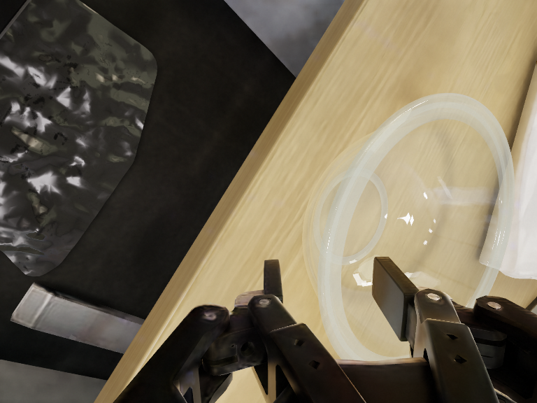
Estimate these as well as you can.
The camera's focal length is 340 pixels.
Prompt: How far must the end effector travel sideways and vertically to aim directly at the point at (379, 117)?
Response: Right: 6.1 centimetres and up: 7.5 centimetres.

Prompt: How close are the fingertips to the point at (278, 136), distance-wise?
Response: 9.9 centimetres.

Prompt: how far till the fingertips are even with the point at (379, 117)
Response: 11.6 centimetres.

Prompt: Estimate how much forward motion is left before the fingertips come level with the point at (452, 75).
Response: 15.9 centimetres.

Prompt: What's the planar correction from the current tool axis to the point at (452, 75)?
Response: Right: 13.7 centimetres and up: 11.2 centimetres.

